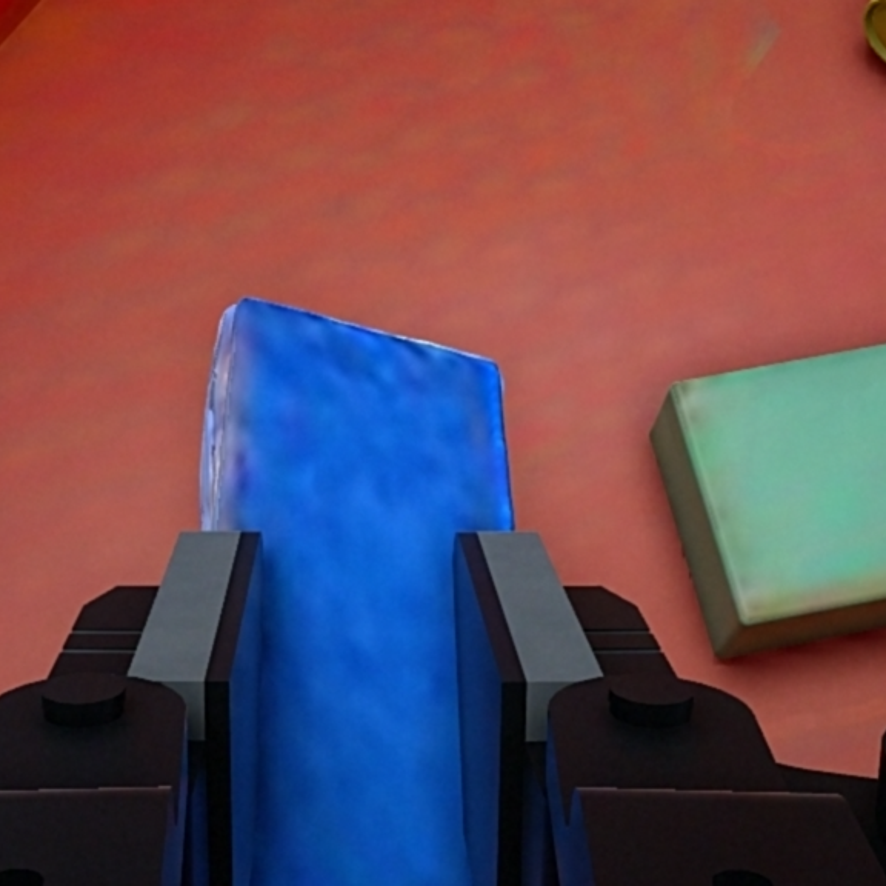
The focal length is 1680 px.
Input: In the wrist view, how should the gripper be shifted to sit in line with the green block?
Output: Adjust 5.6 cm right and 0.7 cm up.
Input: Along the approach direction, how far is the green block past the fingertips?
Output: Looks like 5.0 cm.
